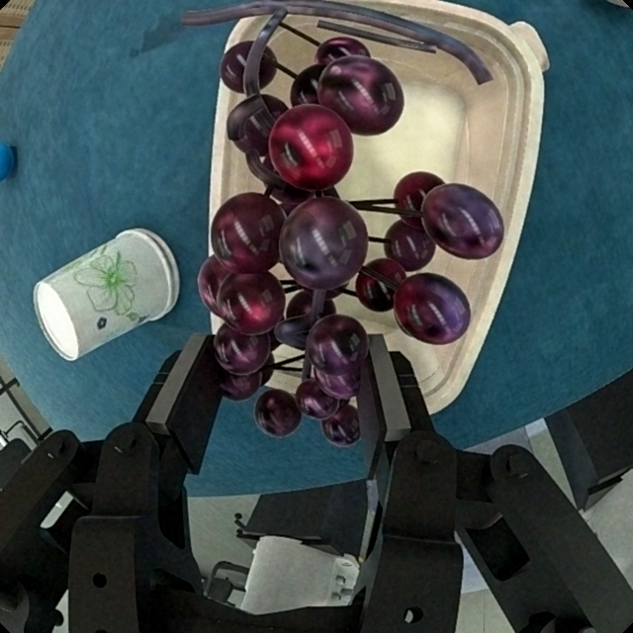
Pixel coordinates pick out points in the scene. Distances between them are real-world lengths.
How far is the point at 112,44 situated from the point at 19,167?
20.7 centimetres

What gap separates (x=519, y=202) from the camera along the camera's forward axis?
85 mm

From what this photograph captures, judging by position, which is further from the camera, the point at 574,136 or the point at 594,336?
the point at 594,336

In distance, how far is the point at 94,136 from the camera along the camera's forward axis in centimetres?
17.0

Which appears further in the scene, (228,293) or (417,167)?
(417,167)

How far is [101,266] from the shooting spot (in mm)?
150

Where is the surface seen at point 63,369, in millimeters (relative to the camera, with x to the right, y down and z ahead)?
(-369, 77, 331)

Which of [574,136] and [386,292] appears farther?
[574,136]

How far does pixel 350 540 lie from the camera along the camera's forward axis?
1.302 feet

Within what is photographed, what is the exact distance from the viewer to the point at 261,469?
284 millimetres

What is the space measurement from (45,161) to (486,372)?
1.418ft

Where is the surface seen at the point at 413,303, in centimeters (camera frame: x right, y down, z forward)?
(2.3, -0.3, 6.8)

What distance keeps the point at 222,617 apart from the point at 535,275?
19.5cm

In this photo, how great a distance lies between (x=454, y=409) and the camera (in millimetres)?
196

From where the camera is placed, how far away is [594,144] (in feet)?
0.33

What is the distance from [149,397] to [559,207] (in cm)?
20.4

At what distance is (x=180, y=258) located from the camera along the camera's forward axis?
198 mm

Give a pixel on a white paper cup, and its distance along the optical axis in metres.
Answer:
(81,323), 0.132 metres
